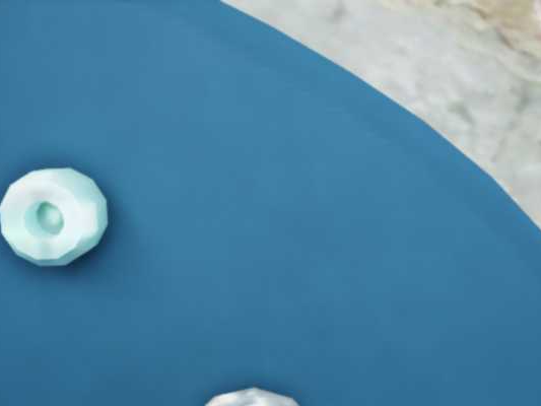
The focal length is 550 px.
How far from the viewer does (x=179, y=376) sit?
99 mm

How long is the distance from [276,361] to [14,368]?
0.047m

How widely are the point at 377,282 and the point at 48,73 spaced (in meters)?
0.067

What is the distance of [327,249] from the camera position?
0.316 ft

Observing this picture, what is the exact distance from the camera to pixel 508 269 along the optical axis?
0.098m

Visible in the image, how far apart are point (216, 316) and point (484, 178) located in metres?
0.056

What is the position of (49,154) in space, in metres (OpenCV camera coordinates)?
(-0.038, -0.008, 0.093)

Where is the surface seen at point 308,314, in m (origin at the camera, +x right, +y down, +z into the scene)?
(0.007, 0.020, 0.098)

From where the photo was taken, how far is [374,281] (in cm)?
9.7

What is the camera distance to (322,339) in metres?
0.098

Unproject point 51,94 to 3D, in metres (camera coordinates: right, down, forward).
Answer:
(-0.037, -0.018, 0.092)

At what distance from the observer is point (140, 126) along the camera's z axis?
0.093 meters

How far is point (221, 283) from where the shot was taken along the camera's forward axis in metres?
0.097

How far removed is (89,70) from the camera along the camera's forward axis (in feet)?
0.302

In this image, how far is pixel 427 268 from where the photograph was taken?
0.097 metres

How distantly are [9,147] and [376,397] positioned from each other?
78mm

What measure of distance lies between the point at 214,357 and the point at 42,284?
3.3 centimetres

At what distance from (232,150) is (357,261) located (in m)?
0.029
